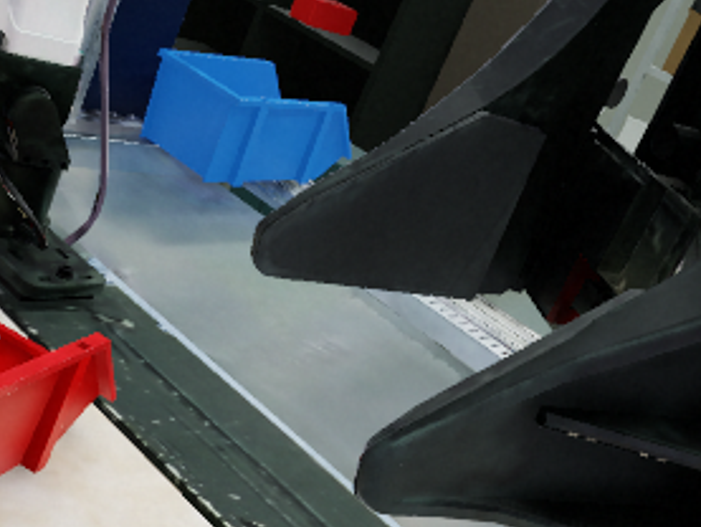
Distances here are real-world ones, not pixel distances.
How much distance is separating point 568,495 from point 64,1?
62.1 centimetres

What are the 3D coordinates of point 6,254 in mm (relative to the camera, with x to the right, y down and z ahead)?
(-248, -7, 757)

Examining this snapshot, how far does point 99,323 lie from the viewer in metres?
0.761

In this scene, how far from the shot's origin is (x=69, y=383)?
1.816 feet

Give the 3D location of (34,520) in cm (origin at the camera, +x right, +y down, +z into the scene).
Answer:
(-16.1, 13.1, 53.9)

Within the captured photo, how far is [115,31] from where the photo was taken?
1.200 meters

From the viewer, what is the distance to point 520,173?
0.248 meters

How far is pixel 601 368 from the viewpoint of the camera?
0.172 m

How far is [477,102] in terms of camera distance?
0.236 meters

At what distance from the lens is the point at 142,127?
123.1 centimetres

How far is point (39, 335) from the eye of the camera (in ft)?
2.330

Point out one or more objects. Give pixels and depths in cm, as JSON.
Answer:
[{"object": "blue bin", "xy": [244, 115], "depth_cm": 116.2}]

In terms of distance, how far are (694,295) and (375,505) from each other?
2.59 inches

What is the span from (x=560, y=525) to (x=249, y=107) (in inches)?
39.74
